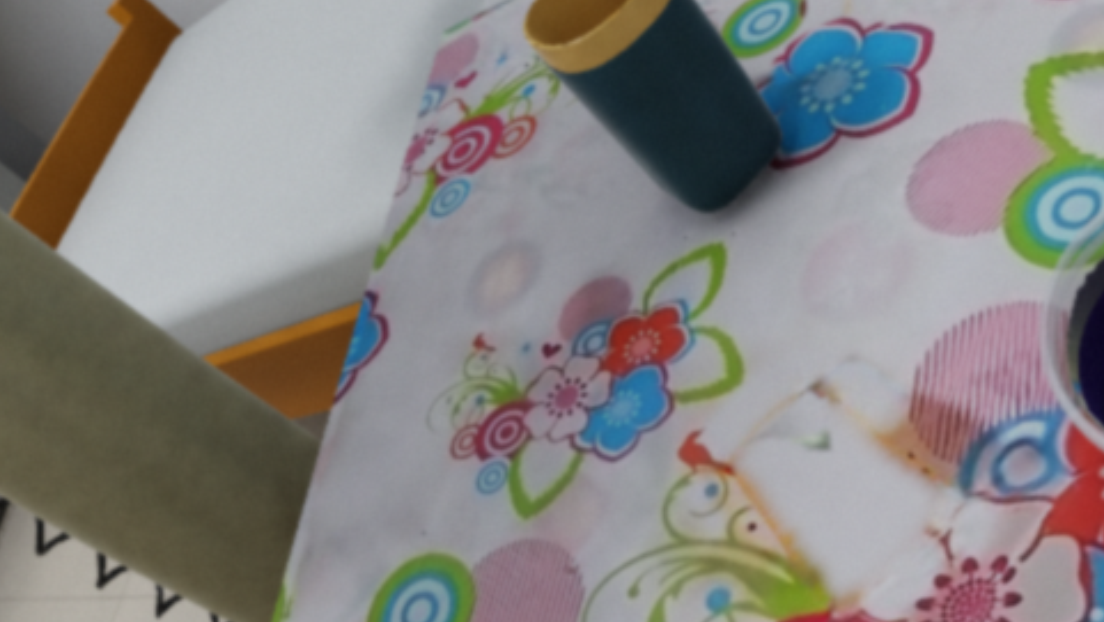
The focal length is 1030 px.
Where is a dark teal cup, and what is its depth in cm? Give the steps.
Pixel: (685, 76)
Edge pixels: (602, 126), (713, 26)
Size in pixels = sqrt((713 - 602)**2 + (126 - 26)**2) = 149 px
True size ~ 6.1 cm
Distance from the camera = focal length * true size / size in pixels = 1030 * 6.1 / 149 = 42.2 cm
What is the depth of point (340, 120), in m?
1.291
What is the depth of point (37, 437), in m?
0.576
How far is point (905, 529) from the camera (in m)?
0.291
